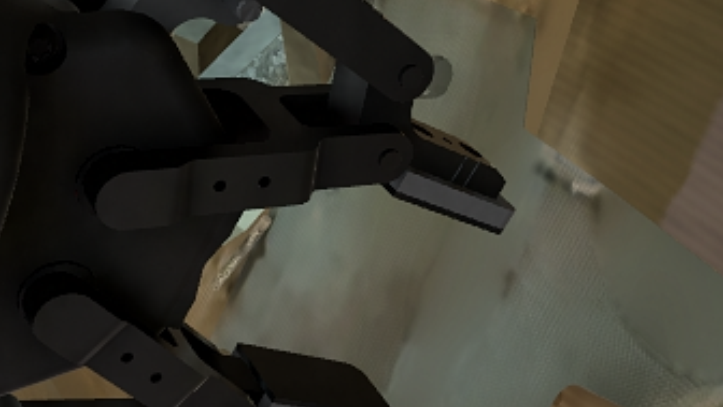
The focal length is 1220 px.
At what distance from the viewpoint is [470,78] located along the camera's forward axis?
0.567 m

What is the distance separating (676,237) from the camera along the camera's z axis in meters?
0.439

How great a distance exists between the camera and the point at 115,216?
224mm

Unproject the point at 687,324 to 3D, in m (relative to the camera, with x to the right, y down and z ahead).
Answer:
(0.117, 0.043, 0.428)

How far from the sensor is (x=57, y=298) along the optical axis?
0.744 feet

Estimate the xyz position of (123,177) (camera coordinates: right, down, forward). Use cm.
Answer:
(-4.2, -0.4, 22.1)

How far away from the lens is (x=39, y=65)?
0.708 feet

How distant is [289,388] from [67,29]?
10.6cm

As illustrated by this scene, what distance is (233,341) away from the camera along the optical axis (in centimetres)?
66.6

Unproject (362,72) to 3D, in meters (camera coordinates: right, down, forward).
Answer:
(0.000, -0.026, 0.242)

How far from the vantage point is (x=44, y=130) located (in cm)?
21.9

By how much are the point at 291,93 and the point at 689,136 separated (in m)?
0.231

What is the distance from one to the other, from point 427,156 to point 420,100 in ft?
1.078

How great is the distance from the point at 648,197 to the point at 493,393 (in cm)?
10.6

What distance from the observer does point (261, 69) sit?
27.97 inches

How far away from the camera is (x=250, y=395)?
0.915 feet
